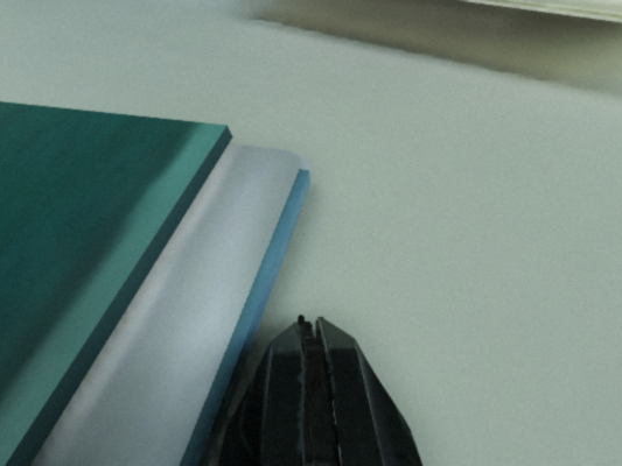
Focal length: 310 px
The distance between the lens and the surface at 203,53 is 0.217 m.
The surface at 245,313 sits 0.090 m from the camera.
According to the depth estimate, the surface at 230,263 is 0.099 m from the camera.
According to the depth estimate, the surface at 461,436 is 0.083 m from the camera.
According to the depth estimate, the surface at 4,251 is 0.099 m from the camera.
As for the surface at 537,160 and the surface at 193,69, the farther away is the surface at 193,69.
